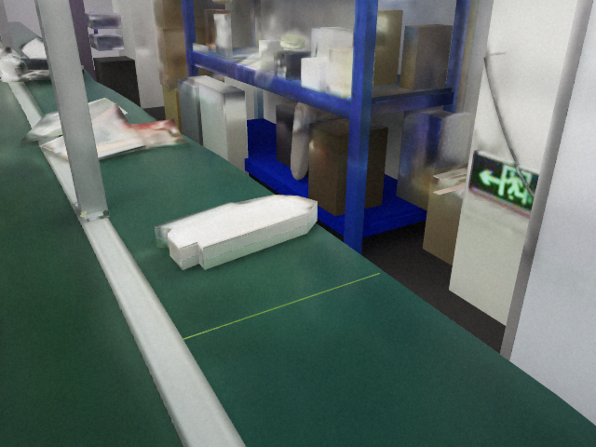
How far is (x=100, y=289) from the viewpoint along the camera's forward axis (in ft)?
2.258

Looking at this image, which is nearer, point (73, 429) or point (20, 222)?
point (73, 429)

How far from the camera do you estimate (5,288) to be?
68.9 cm

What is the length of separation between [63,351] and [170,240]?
0.223 meters

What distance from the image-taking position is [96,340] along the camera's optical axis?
0.590 meters

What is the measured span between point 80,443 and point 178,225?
0.374 metres

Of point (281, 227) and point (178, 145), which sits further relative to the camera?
point (178, 145)

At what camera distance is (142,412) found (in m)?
0.492

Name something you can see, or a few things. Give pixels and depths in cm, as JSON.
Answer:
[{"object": "plastic bags", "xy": [109, 125], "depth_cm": 134.2}, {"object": "white notched block", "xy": [280, 228], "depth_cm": 79.6}, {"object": "pale packet", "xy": [49, 126], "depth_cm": 137.4}]

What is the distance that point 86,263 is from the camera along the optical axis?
2.466 ft

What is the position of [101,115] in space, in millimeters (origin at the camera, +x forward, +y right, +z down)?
(1422, -549, -304)

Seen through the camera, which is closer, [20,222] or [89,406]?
[89,406]

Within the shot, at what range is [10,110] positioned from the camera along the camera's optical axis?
5.384ft

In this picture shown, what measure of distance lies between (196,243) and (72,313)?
7.33 inches

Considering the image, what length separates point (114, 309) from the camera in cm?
64.5

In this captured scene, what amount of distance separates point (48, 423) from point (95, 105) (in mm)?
1255

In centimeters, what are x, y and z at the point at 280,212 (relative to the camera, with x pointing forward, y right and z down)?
(82.2, -2.8, -1.7)

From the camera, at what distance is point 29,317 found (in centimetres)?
63.0
